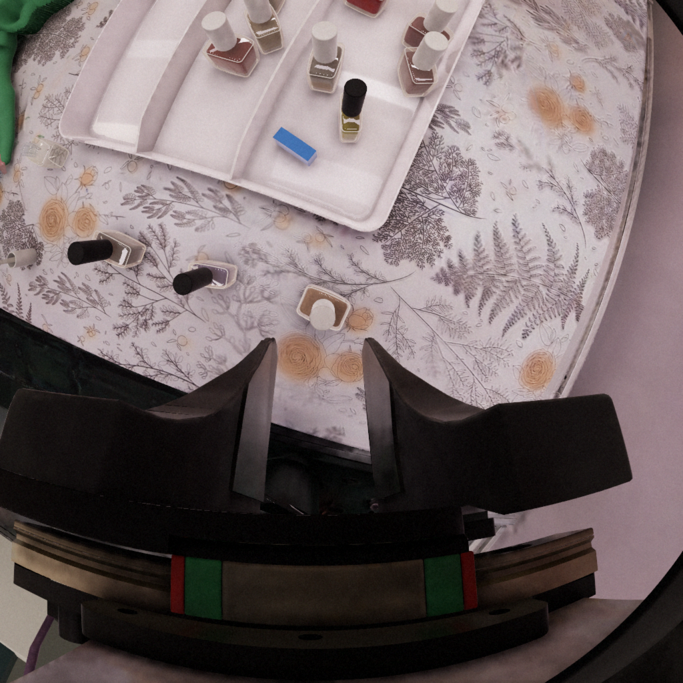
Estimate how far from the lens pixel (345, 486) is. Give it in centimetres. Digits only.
29.5
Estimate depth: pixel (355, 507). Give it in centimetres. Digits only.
30.5
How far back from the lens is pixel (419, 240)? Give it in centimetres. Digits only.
24.4
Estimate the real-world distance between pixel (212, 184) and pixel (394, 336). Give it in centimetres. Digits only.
18.2
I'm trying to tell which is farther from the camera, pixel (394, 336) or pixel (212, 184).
pixel (394, 336)
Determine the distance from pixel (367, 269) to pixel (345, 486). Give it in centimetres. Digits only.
19.1
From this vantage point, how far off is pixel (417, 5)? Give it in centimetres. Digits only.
17.7
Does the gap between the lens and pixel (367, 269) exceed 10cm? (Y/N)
Y
